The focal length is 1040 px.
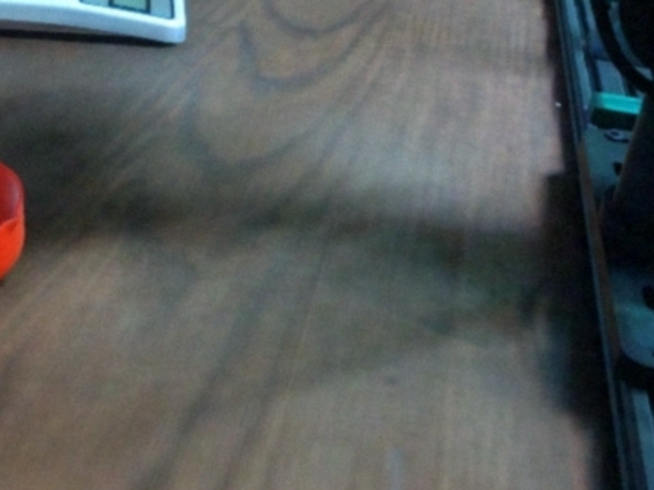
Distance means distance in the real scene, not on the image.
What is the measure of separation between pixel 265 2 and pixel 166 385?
41.7 centimetres

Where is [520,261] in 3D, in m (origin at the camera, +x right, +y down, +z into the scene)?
(0.084, 0.007, 0.453)

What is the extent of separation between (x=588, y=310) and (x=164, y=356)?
0.574 feet

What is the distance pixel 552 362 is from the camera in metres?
0.391

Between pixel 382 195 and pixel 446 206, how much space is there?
3.1cm

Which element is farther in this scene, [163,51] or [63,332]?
[163,51]

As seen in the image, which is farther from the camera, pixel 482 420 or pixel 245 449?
pixel 482 420

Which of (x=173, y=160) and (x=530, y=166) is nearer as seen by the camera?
(x=173, y=160)

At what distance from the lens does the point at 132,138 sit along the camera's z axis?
510mm

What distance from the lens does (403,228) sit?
0.465 metres

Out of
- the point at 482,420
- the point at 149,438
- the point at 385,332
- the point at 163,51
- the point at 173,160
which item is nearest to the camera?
the point at 149,438

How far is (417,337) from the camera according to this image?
0.394 m

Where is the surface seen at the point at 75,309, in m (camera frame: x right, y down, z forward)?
(-0.093, 0.024, 0.383)

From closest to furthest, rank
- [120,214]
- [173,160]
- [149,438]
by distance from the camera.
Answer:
[149,438] → [120,214] → [173,160]

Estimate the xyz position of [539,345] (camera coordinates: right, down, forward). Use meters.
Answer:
(0.081, 0.039, 0.399)

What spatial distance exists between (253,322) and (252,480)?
0.083 metres

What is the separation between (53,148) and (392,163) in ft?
0.540

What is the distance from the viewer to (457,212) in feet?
1.588

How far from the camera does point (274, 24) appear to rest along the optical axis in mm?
675

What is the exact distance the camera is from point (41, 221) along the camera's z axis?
0.433 meters

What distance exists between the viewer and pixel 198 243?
433 mm

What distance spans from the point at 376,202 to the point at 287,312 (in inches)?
4.08

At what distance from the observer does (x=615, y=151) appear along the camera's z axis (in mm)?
497
